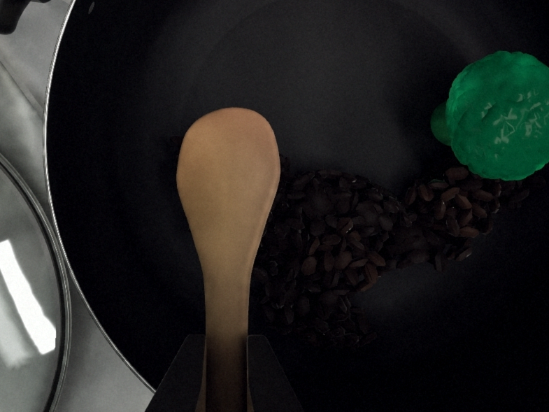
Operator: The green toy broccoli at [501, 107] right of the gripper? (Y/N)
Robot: Y.
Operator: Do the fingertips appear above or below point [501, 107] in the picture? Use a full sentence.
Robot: The fingertips appear below point [501, 107] in the picture.
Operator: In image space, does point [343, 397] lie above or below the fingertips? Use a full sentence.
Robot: Point [343, 397] appears below the fingertips in the photo.
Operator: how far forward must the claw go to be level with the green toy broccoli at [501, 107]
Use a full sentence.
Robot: The fingertips would draw level with the green toy broccoli at [501, 107] after a forward move of 11.6 cm.
